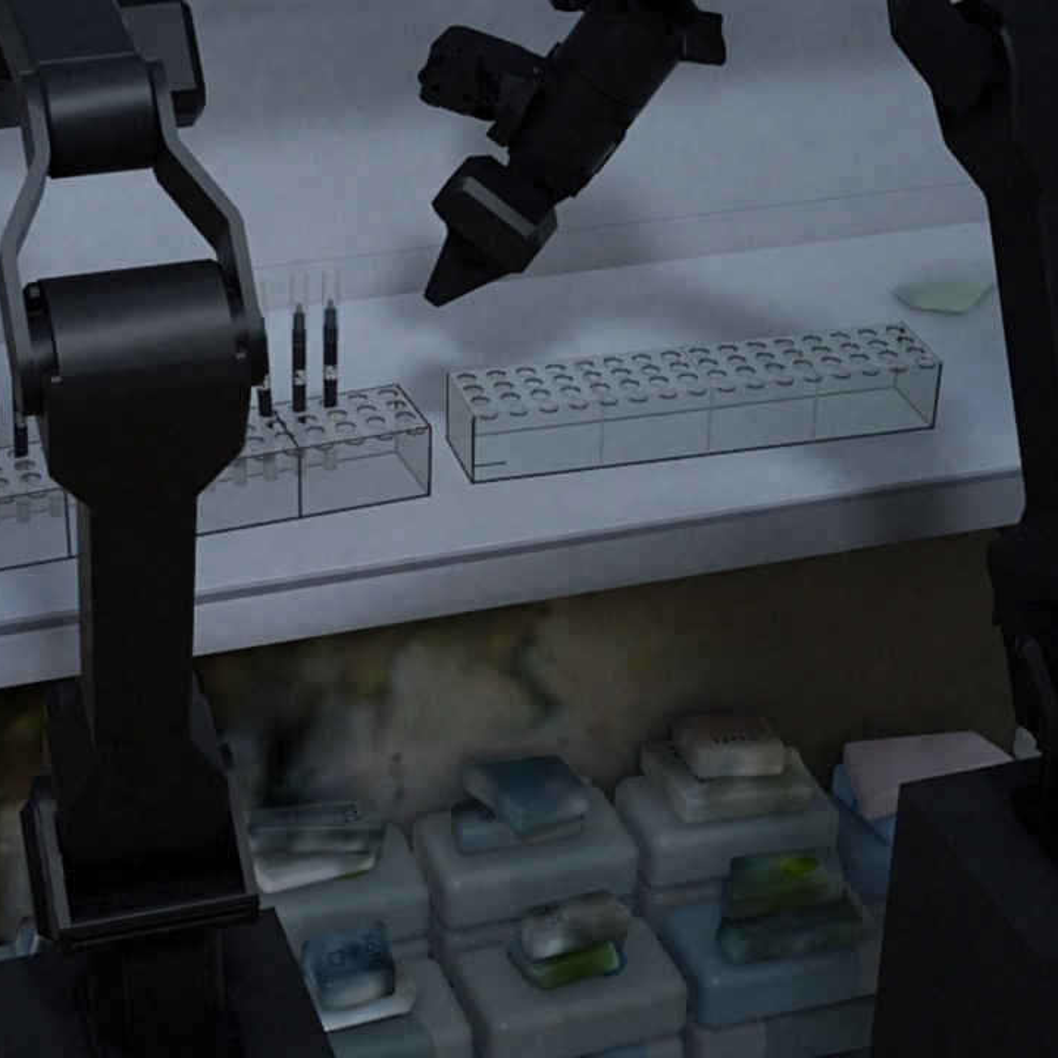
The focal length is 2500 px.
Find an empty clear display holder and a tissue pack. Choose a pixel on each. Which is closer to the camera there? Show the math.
Empty clear display holder: pixel (669, 420), depth ≈ 151.6 cm
Tissue pack: pixel (291, 872), depth ≈ 186.6 cm
Depths: 151.6 < 186.6
Closer to the camera: empty clear display holder
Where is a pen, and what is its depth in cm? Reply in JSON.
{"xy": [326, 331], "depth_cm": 146.4}
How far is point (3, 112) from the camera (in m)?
1.14
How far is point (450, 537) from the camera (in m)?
1.45
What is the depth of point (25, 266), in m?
1.65
